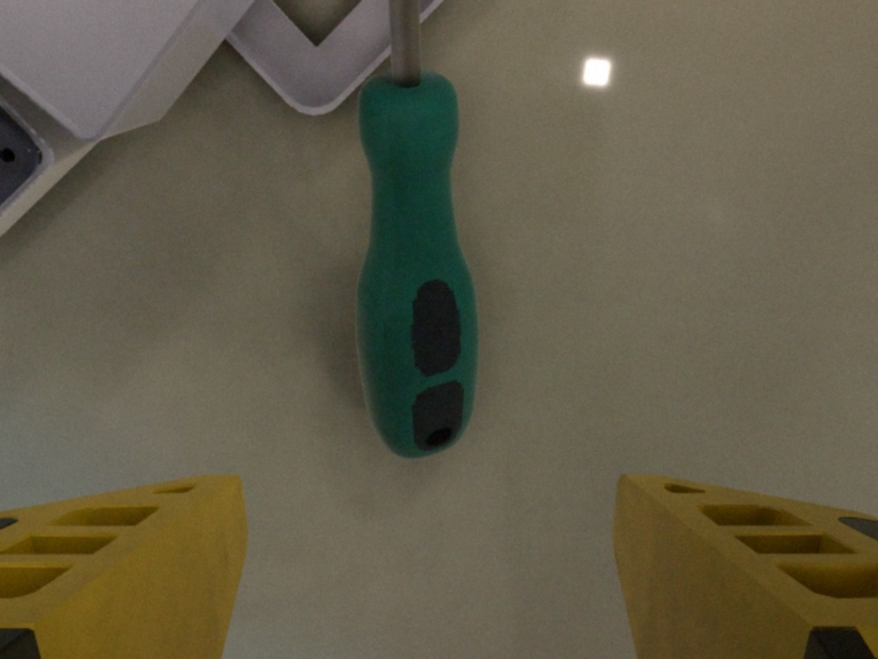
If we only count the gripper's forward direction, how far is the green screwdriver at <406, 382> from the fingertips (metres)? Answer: 0.059 metres from the fingertips.
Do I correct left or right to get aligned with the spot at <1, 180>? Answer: Going by the photo, left.
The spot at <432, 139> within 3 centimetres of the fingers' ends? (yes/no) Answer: No.
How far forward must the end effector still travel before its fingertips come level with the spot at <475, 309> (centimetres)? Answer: 6.5 centimetres or so.
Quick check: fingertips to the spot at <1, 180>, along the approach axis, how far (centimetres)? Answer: The spot at <1, 180>: 5.7 centimetres.
